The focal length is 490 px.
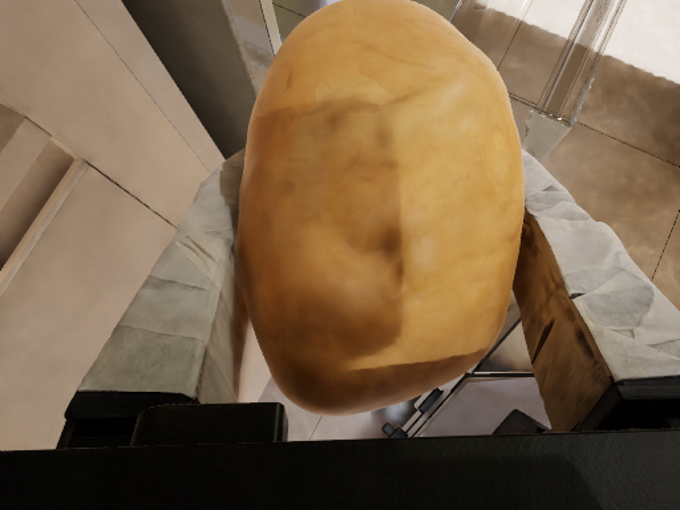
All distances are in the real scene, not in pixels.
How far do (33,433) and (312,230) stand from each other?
1.071 ft

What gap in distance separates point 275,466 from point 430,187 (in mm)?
48

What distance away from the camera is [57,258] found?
256 millimetres

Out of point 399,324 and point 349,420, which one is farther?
point 349,420

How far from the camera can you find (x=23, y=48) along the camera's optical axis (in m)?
0.18

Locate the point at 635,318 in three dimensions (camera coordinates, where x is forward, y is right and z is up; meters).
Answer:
(0.074, 0.045, -0.010)

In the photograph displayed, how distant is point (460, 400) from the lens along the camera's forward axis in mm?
968

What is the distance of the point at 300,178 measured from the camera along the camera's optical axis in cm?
8.4

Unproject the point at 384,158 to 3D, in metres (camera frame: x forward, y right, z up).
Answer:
(0.080, 0.007, 0.016)

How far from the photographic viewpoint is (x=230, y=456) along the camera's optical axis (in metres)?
0.05

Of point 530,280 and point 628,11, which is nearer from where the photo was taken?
point 530,280

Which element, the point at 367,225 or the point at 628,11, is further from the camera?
the point at 628,11

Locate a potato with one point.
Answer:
[407, 245]

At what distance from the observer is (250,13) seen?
0.905ft

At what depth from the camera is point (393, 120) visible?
0.267 ft

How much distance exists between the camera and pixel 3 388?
0.27 m

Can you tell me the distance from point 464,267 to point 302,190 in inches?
1.19

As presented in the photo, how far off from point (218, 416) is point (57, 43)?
200 mm
